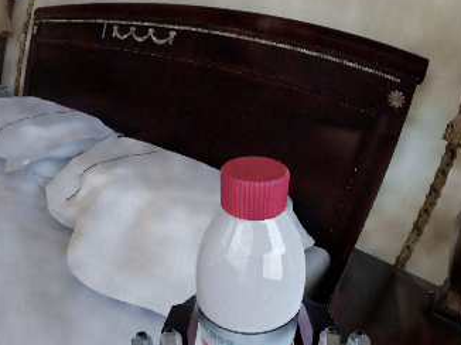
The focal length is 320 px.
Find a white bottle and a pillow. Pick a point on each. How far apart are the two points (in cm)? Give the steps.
White bottle: pixel (262, 331), depth: about 16.1 cm
Pillow: pixel (20, 142), depth: about 91.1 cm
Offset in the image plane: about 82.6 cm
Depth offset = 91.1 - 16.1 = 75.0 cm
Distance = sqrt(offset in the image plane^2 + depth offset^2) = sqrt(82.6^2 + 75.0^2) = 111.6 cm
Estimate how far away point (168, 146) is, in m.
1.152
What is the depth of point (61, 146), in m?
0.946
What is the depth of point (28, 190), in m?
0.794
